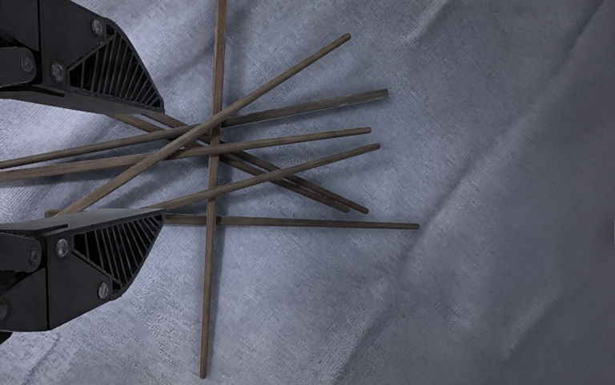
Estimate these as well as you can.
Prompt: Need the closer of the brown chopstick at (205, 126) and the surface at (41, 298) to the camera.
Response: The surface at (41, 298)

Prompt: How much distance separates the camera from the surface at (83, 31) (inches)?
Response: Approx. 5.5 in

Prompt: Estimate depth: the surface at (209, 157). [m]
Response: Approx. 0.325 m

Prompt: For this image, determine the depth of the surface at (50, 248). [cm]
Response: Approx. 12.7 cm

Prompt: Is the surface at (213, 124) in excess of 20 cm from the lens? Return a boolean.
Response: True

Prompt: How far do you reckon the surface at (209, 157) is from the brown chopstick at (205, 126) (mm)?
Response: Approx. 23 mm

